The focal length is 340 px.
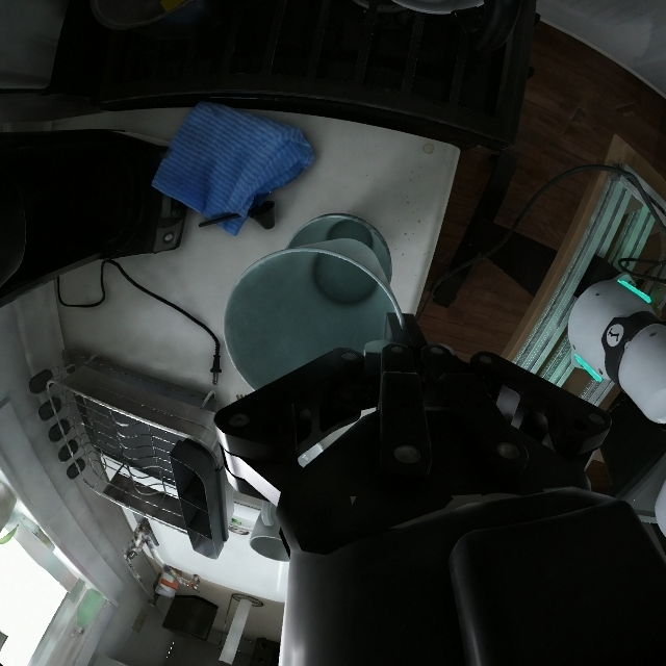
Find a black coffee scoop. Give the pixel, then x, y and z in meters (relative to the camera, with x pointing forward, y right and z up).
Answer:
[266, 216], at (0.371, -0.076, 0.134)

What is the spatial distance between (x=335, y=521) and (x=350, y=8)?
1.623 ft

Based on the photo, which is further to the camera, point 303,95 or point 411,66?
point 303,95

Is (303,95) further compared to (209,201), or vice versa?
(209,201)

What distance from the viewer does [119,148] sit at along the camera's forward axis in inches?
12.90

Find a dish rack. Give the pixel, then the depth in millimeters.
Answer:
(105, 395), 444 millimeters

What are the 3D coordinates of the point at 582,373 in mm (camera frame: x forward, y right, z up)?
(565, 511, -82)

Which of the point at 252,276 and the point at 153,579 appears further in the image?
the point at 153,579

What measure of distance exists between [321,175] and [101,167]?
0.296m

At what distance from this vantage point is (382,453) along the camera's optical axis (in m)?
0.073

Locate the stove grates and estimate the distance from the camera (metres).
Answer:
(519, 71), 0.249 metres

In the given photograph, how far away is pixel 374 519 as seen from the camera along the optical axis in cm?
6.2

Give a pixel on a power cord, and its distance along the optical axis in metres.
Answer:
(216, 362), 0.481 metres

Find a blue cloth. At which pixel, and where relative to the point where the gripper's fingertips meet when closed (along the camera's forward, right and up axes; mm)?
[245,172], offset (191, -136, 189)

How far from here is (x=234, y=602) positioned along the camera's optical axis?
1059 millimetres

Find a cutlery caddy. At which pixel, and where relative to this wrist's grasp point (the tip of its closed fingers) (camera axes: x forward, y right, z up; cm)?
[199, 515], offset (34.0, -27.0, -32.4)

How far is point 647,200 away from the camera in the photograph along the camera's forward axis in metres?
0.349

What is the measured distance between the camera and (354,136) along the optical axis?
34.3 centimetres

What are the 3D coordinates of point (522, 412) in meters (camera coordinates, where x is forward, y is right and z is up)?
(0.106, 0.068, -0.028)

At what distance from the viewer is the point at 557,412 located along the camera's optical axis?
0.296 ft

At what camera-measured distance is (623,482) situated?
17.18 inches

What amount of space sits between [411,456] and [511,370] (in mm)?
64

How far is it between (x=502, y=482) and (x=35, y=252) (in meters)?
0.495
